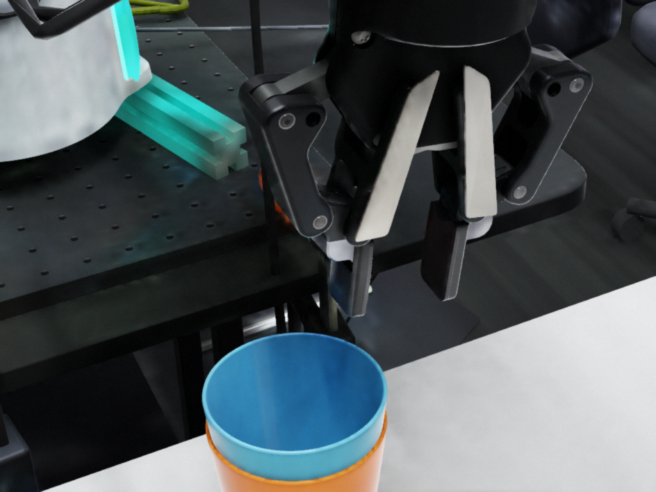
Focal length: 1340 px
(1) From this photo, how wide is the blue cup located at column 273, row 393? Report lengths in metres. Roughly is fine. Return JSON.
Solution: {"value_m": 0.08}
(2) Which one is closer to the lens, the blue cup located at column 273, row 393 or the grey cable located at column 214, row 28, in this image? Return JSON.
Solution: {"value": "blue cup"}
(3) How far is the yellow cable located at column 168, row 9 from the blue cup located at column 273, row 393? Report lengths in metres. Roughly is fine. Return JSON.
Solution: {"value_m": 0.50}
